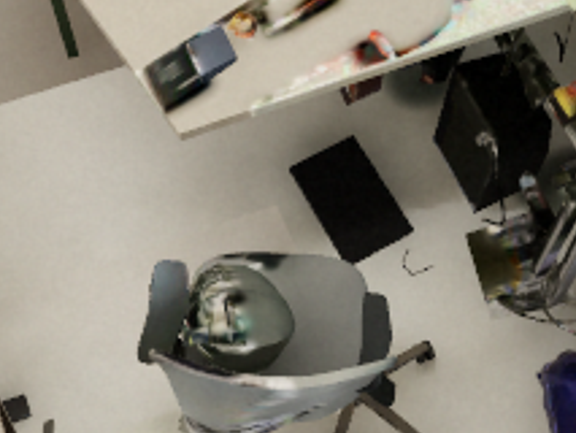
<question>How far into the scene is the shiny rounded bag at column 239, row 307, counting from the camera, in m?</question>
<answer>approx. 2.06 m</answer>
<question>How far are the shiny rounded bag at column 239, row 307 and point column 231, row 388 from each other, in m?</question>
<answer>approx. 0.20 m</answer>
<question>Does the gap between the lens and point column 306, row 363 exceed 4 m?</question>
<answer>no</answer>
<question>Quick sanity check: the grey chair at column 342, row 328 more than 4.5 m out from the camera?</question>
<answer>no</answer>
